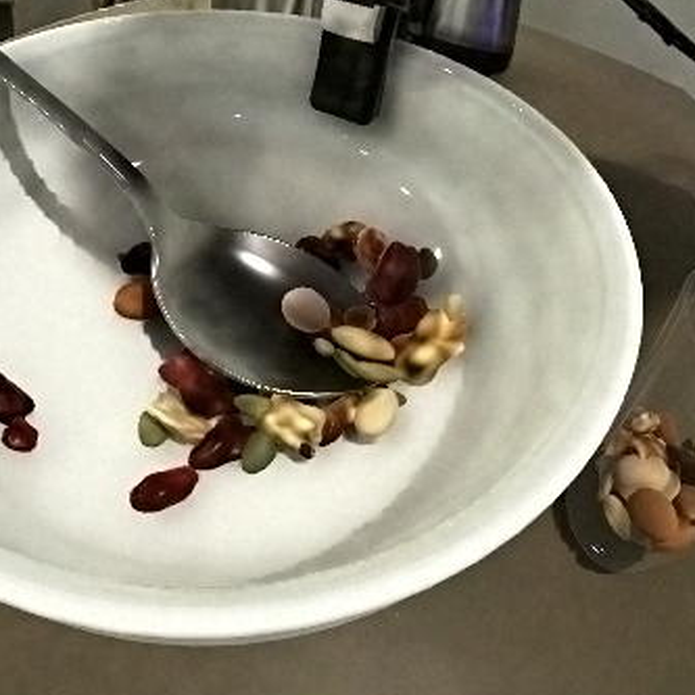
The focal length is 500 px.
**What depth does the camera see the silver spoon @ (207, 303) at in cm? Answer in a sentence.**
It's 11.8 centimetres away.

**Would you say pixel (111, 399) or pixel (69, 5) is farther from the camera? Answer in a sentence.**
That's pixel (69, 5).

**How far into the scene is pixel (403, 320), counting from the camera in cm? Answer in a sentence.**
I'd estimate 12.5 centimetres.

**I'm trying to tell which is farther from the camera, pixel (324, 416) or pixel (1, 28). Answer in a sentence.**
My answer is pixel (1, 28).

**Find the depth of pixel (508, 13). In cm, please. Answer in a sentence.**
Its depth is about 40.8 centimetres.

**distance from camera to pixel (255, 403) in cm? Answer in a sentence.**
The camera is 10.7 centimetres from pixel (255, 403).

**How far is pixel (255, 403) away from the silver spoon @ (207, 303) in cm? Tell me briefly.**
roughly 2.9 centimetres

